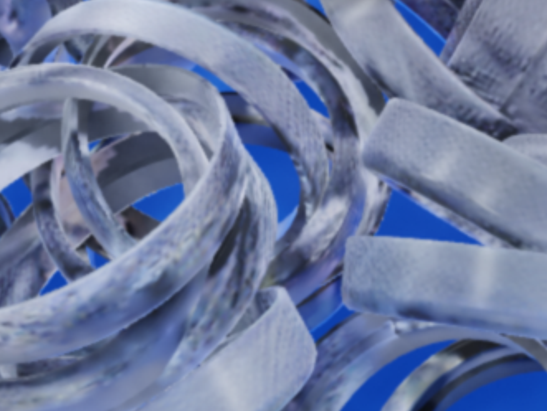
If I drew a straight line from the surface at [50, 170] to the surface at [371, 192], how long would it be? -> 5.8 cm.
Find the distance between the surface at [433, 276] and the camera. -> 17.1 cm.
What's the camera's distance to the surface at [494, 56]? -> 20.6 cm.
Which is the more distant of the surface at [451, 321] and the surface at [50, 170]? -> The surface at [50, 170].
